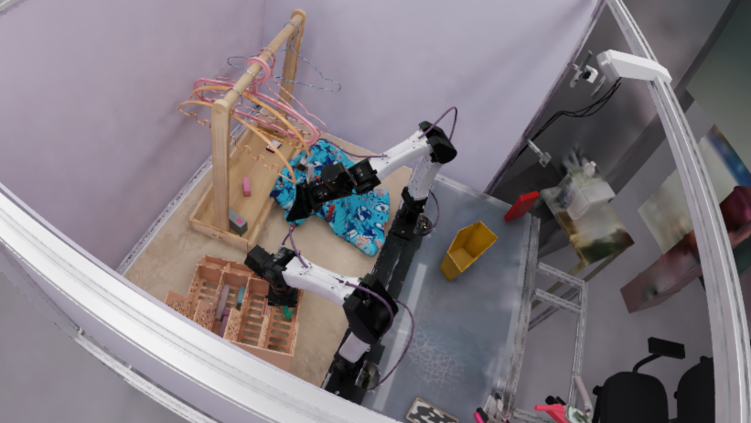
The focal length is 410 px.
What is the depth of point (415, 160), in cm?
170.2
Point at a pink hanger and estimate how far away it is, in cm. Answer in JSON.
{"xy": [277, 103], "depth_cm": 111.8}
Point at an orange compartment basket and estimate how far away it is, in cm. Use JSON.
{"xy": [214, 276], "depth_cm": 120.2}
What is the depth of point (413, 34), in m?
1.322
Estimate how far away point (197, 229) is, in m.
1.330
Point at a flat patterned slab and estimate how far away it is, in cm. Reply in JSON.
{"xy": [428, 421], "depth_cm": 103.4}
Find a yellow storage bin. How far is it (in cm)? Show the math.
Location: (479, 233)
Edges: (440, 271), (486, 226)
Size in the image = √((486 − 440)² + (271 − 226)²) = 64 px
Real size ≈ 22.6 cm
Distance from the camera = focal length × real size / size in the image = 410 × 22.6 / 64 = 144.8 cm
